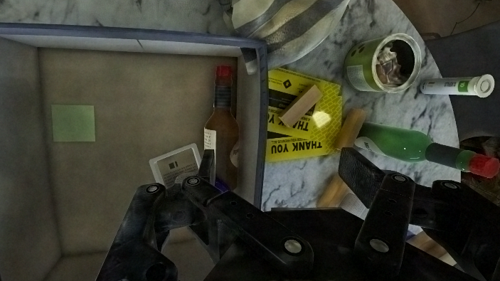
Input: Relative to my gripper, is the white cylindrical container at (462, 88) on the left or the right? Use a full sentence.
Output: With respect to the fingers, the white cylindrical container at (462, 88) is located on the right.
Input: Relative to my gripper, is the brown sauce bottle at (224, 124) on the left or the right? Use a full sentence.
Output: With respect to the fingers, the brown sauce bottle at (224, 124) is located on the left.
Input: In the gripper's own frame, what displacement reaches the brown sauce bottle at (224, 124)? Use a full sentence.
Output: It's 4.0 cm left, 2.5 cm down and 14.0 cm forward in the gripper's frame.
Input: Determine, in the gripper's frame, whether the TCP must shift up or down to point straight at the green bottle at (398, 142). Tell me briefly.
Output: It's down.
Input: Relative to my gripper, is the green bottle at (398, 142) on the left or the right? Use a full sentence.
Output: With respect to the fingers, the green bottle at (398, 142) is located on the right.
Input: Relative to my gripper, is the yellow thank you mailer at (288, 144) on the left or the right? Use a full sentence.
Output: With respect to the fingers, the yellow thank you mailer at (288, 144) is located on the right.
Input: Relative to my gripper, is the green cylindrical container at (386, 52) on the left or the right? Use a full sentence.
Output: With respect to the fingers, the green cylindrical container at (386, 52) is located on the right.
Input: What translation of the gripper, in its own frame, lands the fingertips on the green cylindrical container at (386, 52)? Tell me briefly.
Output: It's 20.5 cm right, 6.6 cm up and 21.4 cm forward.
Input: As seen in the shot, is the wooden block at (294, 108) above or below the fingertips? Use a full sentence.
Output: In the shot, the wooden block at (294, 108) is above the fingertips.
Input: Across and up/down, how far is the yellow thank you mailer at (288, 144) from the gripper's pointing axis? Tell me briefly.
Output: Move the gripper 6.7 cm right and 8.2 cm down.
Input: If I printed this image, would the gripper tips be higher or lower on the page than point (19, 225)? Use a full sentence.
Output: The gripper tips are higher in the image.
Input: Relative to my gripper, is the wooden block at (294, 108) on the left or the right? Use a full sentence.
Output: With respect to the fingers, the wooden block at (294, 108) is located on the right.
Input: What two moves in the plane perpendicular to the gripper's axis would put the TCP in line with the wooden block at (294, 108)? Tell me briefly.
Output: You'd move 6.8 cm right and 1.8 cm down.
